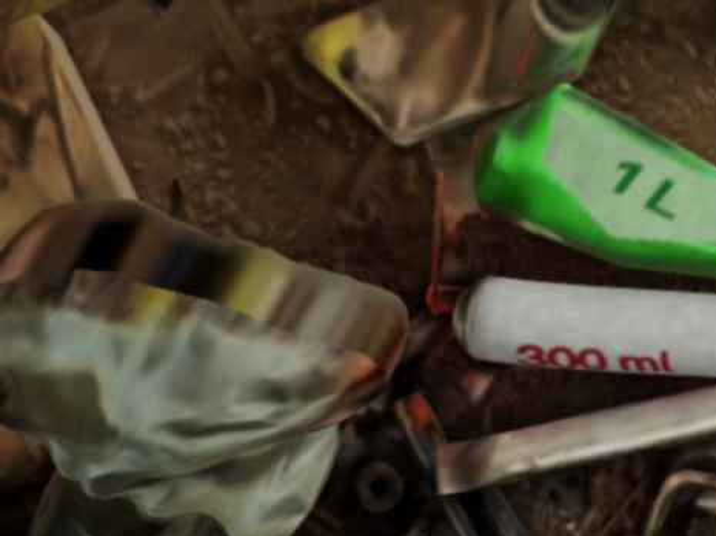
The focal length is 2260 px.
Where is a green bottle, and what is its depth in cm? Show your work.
Location: (615, 199)
Opposite edges: (601, 258), (652, 131)
Span in the image = √((652 − 601)² + (258 − 131)²) = 137 px
Actual span ≈ 8.4 cm
Depth = focal length × actual span ÷ span in the image = 2260 × 8.4 ÷ 137 = 138.6 cm
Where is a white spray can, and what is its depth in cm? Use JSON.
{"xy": [588, 339], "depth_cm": 134.9}
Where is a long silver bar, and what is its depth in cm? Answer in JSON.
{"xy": [653, 425], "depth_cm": 136.2}
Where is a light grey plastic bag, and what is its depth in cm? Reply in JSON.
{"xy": [137, 367], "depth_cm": 123.9}
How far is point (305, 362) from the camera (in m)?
1.286
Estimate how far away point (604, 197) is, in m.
1.353
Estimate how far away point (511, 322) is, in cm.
134.9
